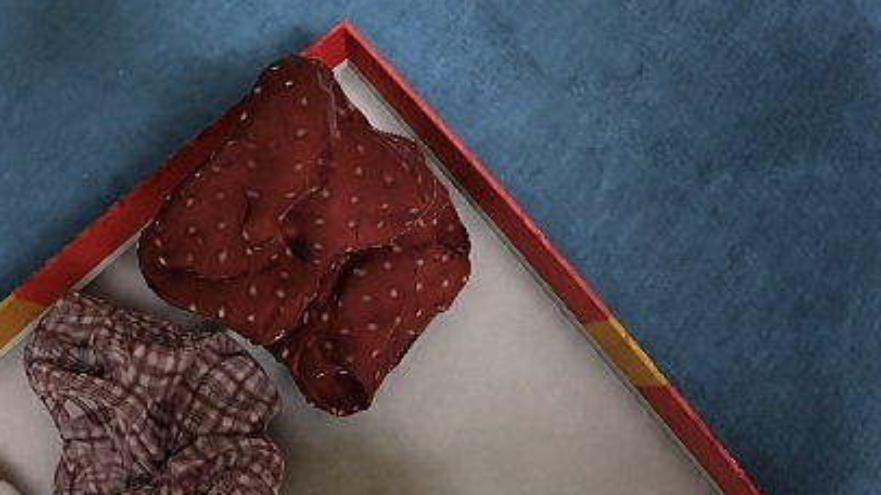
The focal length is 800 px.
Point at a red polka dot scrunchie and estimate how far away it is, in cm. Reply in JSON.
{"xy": [337, 259], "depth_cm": 23.0}
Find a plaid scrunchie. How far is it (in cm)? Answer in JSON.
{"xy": [124, 472], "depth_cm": 22.5}
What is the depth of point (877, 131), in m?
0.270
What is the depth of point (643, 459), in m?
0.245
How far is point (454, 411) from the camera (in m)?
0.248
